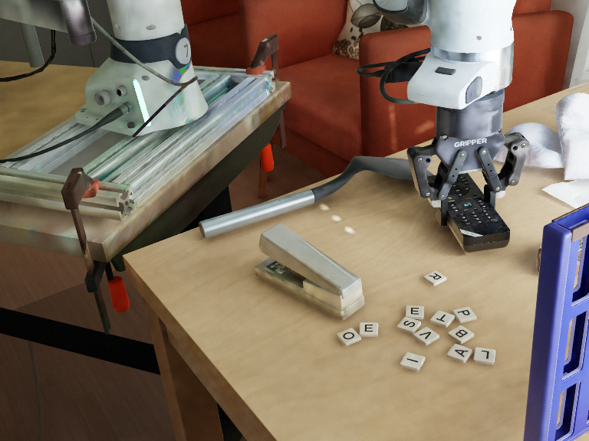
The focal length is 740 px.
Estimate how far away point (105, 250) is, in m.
0.995
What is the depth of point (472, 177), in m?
1.021
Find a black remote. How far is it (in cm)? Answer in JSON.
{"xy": [472, 207], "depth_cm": 89.2}
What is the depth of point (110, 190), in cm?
104.8
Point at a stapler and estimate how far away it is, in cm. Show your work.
Position in the image: (291, 272)
Edges: (259, 243), (357, 310)
Size in pixels = √((357 − 259)² + (310 − 243)²) = 119 px
Physical size ≈ 13.5 cm
Depth = focal length × physical size / size in pixels = 740 × 13.5 / 119 = 83.9 cm
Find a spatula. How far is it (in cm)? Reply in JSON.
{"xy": [404, 170], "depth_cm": 102.1}
